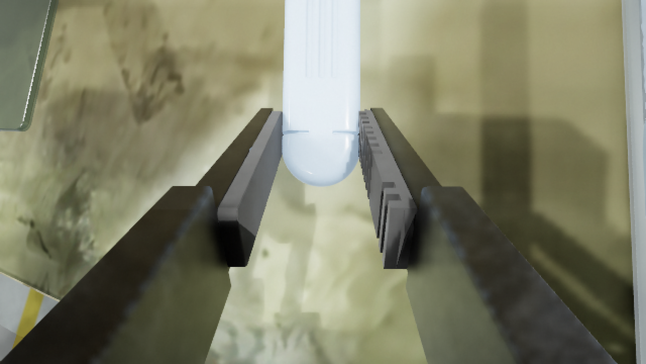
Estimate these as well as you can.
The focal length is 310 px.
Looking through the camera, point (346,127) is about 3.5in away.
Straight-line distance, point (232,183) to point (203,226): 0.5in.
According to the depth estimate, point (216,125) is 8.8in from the camera.
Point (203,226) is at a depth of 1.6in.
